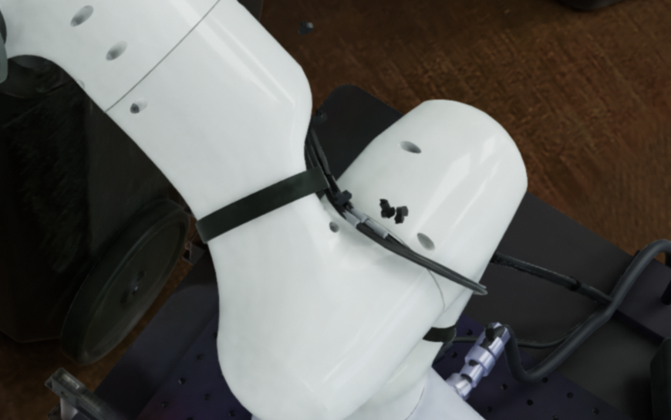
3D distance between point (73, 138) and point (274, 271) - 0.8m
point (112, 160) depth value - 2.0m
camera range to point (73, 138) - 1.9m
point (515, 86) camera range - 2.6m
point (507, 248) depth - 1.6m
deeper of point (545, 44) and point (274, 271) - point (545, 44)
point (146, 409) depth (from camera) - 1.5m
